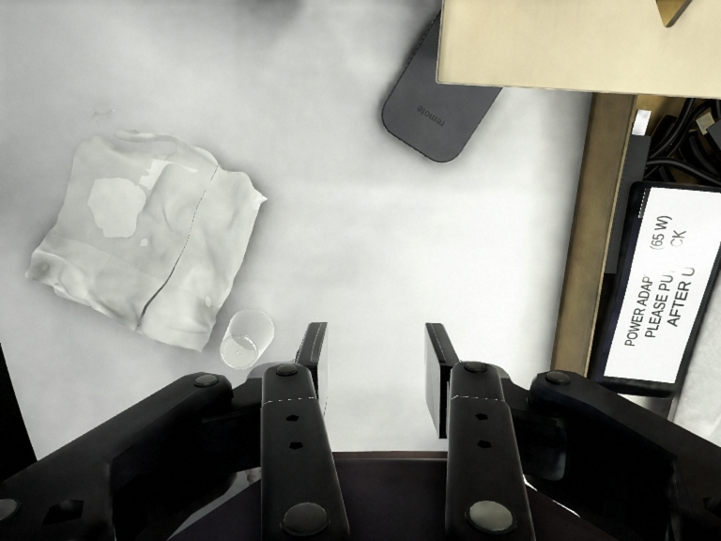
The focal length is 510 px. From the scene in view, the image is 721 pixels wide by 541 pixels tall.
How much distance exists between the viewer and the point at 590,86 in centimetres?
14.6

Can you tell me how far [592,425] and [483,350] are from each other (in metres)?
0.206

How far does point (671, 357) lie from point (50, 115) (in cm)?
35.6

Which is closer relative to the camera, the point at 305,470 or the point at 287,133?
the point at 305,470

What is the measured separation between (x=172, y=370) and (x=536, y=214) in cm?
23.7

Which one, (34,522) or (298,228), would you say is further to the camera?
(298,228)

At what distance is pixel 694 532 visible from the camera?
0.075m

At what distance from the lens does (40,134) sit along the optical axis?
0.279 m

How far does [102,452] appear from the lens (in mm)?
92

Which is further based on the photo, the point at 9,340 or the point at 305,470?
the point at 9,340

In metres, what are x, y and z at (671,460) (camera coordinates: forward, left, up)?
(0.090, -0.055, -0.034)

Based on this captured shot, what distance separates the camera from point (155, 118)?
27.6cm

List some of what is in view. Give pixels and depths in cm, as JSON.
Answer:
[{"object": "clear cap", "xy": [244, 336], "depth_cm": 27.3}]

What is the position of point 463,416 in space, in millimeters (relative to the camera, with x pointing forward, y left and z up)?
(95, -19, -27)

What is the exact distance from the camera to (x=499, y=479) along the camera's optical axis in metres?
0.077

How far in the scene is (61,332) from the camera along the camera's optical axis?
1.015 feet

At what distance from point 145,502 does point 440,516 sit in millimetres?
59

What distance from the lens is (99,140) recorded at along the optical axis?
278 millimetres
